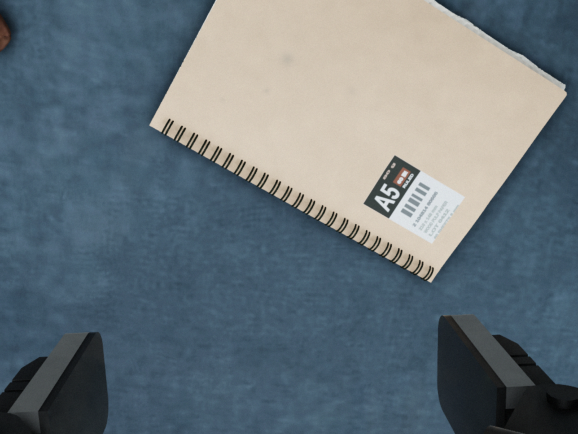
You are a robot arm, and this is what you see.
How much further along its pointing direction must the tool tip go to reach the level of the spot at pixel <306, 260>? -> Roughly 0.297 m.
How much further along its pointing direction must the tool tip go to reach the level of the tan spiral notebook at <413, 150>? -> Roughly 0.284 m.
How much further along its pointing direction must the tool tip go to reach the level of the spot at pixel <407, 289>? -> Roughly 0.299 m.
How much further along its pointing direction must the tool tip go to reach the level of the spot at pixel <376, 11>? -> Roughly 0.282 m.
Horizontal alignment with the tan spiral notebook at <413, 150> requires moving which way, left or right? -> From what I can see, right.
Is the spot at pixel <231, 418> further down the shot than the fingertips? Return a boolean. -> True.
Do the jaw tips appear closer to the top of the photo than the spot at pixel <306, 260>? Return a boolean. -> False.
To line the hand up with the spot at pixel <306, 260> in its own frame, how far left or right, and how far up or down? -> Shift 0.029 m right and 0.065 m down.
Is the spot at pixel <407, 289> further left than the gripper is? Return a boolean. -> false
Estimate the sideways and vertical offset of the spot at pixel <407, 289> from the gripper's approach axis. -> Shift 0.099 m right and 0.087 m down.
